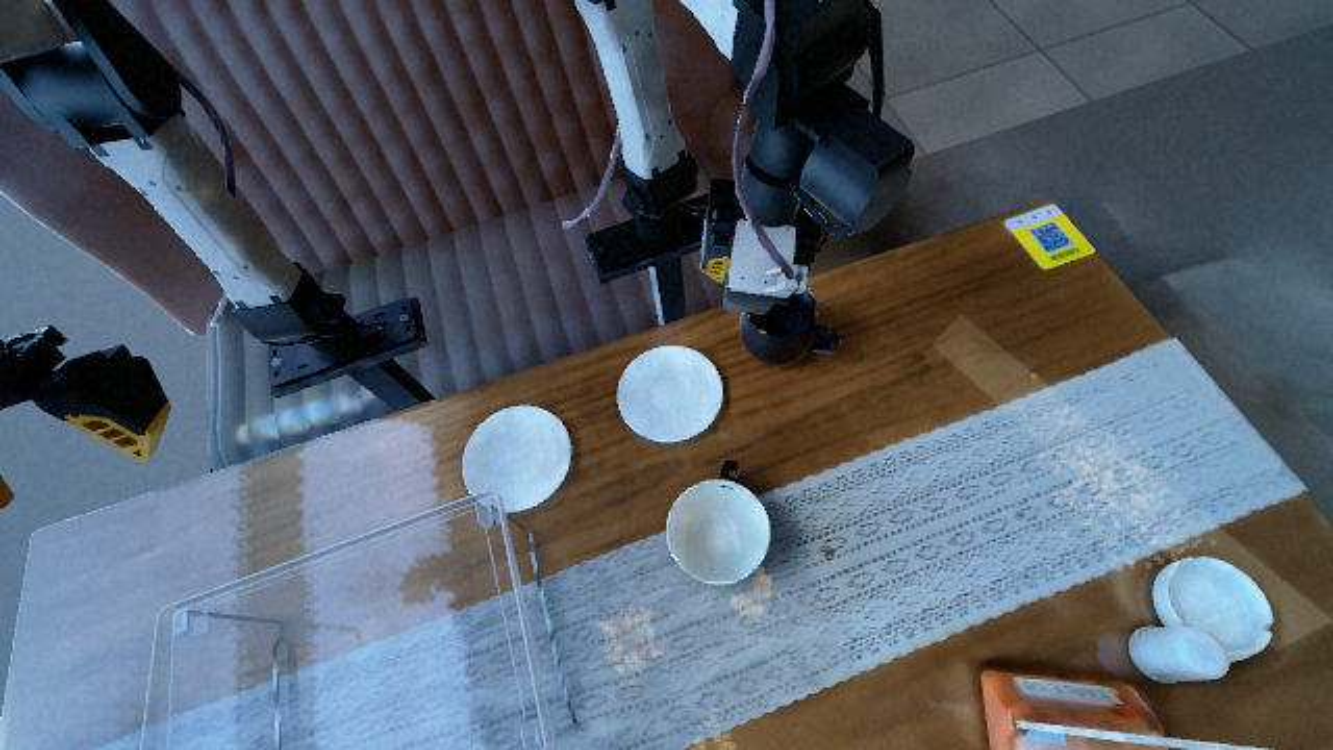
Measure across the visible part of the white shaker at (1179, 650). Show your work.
Actual span ≈ 4.9 cm
Endpoints: (1179, 627), (1179, 681)
Span in pixels = 681 − 627 = 54 px
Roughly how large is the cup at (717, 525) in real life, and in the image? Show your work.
Actual span ≈ 10.4 cm
Endpoints: (689, 489), (753, 571)
Span in pixels = √((753 − 689)² + (571 − 489)²) = 104 px
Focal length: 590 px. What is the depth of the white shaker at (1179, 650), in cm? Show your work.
Distance = focal length × actual span / span in pixels = 590 × 4.9 / 54 = 53.5 cm
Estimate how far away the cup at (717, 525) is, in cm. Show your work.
Distance = focal length × actual span / span in pixels = 590 × 10.4 / 104 = 59.0 cm
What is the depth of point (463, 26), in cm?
111.7
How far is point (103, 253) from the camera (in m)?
1.153
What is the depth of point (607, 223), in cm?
129.0
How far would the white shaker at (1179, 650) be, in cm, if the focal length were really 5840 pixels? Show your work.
Distance = focal length × actual span / span in pixels = 5840 × 4.9 / 54 = 529.9 cm
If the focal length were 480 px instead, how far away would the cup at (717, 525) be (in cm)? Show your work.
Distance = focal length × actual span / span in pixels = 480 × 10.4 / 104 = 48.0 cm
